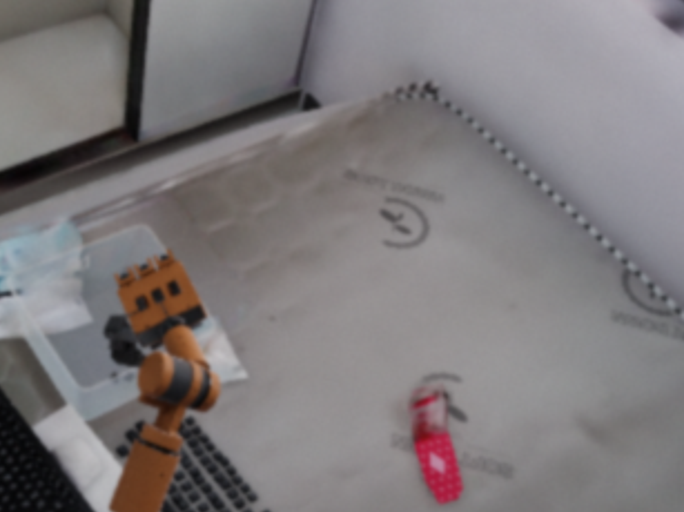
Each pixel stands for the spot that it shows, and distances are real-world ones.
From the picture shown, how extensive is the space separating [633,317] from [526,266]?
0.246 m

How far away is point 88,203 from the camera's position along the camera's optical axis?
2407 millimetres

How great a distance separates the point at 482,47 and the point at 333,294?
774 millimetres

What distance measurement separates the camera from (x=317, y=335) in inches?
90.03

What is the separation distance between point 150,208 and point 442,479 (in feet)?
2.768

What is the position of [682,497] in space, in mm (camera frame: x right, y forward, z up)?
(635, 2209, -453)

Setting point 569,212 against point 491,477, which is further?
point 569,212

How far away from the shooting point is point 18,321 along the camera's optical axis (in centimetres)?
215.3

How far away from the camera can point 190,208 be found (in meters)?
2.445

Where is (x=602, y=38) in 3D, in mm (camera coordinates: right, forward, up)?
(545, 2444, 459)

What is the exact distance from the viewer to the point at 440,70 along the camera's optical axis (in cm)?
289.0

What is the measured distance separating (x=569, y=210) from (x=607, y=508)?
0.769 metres

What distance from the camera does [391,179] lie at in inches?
103.46

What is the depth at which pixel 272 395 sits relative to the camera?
2.170 metres

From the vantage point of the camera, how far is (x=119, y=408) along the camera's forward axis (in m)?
2.080
